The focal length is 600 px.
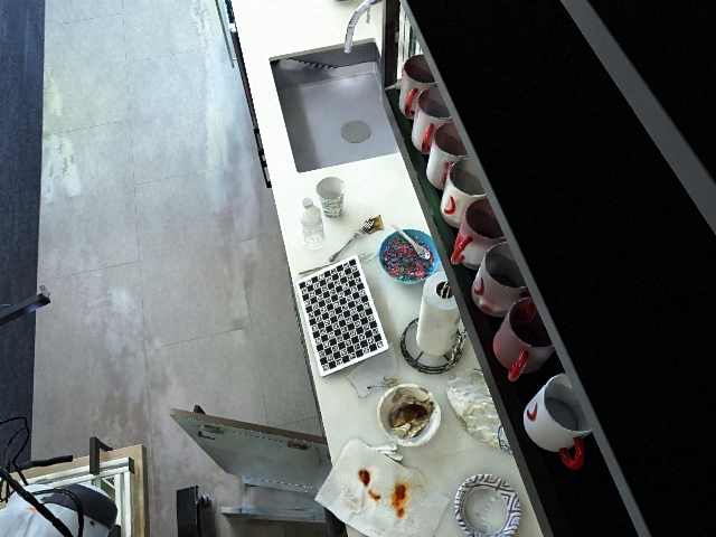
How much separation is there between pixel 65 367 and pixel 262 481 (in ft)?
3.374

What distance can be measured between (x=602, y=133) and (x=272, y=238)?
2.201 m

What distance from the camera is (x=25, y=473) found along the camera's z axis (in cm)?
160.0

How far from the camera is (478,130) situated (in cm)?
76.8

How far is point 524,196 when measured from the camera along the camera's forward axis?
0.714 meters

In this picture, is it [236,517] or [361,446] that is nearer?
[361,446]

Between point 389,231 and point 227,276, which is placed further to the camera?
point 227,276

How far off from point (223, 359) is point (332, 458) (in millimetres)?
1182

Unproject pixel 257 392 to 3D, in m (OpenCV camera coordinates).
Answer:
(-0.413, 0.510, 2.464)

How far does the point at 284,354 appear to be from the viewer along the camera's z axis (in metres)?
2.545

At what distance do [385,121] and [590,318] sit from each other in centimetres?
174.1

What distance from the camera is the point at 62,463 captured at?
1.611m

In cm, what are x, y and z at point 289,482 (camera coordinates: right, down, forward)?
(-24.3, 75.7, 210.8)

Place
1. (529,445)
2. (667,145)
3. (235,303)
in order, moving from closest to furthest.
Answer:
(667,145), (529,445), (235,303)

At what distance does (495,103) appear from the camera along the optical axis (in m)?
0.791

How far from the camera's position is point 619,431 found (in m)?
0.572

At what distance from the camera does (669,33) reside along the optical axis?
419 millimetres
